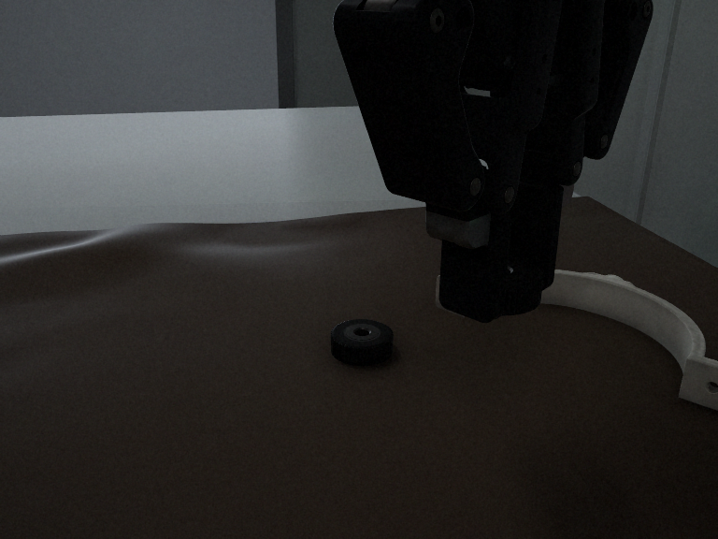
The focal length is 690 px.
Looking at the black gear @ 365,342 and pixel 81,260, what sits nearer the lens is the black gear @ 365,342.
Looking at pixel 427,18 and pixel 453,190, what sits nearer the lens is pixel 427,18.
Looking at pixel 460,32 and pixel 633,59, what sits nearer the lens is pixel 460,32.
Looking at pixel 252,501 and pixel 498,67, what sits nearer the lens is pixel 498,67.
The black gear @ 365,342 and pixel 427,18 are 19.4 centimetres apart.
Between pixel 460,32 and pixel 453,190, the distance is 3.9 centimetres.
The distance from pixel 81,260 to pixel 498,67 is 32.1 centimetres.
